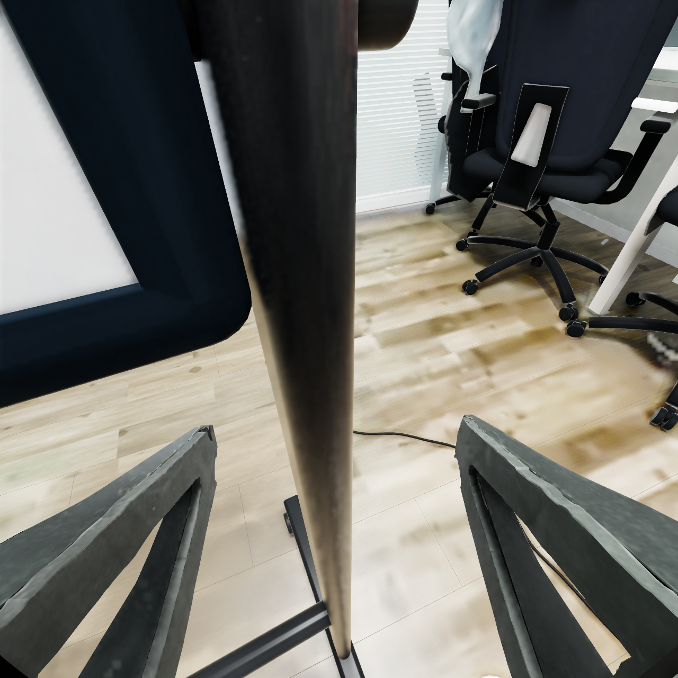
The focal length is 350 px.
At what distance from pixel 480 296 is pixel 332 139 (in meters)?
1.55

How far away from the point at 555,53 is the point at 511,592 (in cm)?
133.6

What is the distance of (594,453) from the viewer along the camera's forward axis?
944 mm

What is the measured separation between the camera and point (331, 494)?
0.466 ft

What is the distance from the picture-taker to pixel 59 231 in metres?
0.06

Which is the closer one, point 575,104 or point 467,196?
point 575,104

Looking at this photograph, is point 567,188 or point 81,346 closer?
point 81,346

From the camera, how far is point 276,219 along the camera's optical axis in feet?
0.20

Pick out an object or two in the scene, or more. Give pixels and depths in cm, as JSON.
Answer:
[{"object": "chair", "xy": [591, 59], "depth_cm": 91.5}]

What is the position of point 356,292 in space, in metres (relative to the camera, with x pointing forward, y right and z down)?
(1.513, 0.075, -0.203)

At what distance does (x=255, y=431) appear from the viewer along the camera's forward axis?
1010mm

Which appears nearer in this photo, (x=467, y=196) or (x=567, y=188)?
(x=567, y=188)

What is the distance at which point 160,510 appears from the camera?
0.229 feet

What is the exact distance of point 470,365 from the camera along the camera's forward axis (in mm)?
1187

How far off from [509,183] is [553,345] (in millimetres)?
602

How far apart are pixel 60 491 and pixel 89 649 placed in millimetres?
387

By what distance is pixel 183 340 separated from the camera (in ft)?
0.26

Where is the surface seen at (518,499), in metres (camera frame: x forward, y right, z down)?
(0.066, 0.034, 0.031)
